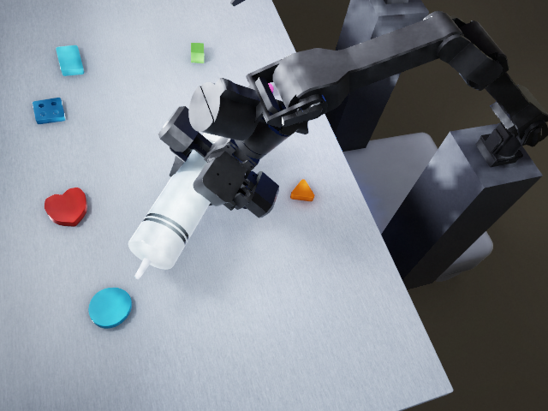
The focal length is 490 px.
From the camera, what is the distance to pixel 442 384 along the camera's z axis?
69.2cm

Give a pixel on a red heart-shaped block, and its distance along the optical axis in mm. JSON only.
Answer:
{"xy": [73, 212], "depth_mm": 742}

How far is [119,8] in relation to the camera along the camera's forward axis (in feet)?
3.355

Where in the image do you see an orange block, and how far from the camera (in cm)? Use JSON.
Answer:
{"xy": [304, 195], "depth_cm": 81.7}

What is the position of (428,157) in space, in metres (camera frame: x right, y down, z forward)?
(0.525, -0.164, 1.637)

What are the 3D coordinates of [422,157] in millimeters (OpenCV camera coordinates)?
(503, -161, 1631)

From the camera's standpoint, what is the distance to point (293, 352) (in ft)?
2.255

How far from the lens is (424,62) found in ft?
1.943

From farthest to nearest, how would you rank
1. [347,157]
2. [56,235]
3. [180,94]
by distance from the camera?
[347,157] > [180,94] > [56,235]

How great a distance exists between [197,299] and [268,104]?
0.312m

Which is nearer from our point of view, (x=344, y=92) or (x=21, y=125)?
(x=344, y=92)

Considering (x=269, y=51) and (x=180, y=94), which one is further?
(x=269, y=51)

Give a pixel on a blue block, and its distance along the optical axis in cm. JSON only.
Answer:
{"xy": [56, 110], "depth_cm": 84.6}

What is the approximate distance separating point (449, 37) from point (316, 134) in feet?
1.223

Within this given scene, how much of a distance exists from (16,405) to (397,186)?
4.019 feet

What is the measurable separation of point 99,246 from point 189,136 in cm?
23.4

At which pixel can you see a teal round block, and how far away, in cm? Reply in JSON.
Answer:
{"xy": [100, 311], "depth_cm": 67.1}

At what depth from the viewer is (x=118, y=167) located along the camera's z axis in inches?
32.01

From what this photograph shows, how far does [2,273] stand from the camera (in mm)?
692

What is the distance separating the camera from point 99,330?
668 millimetres

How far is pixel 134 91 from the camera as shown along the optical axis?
2.976 feet
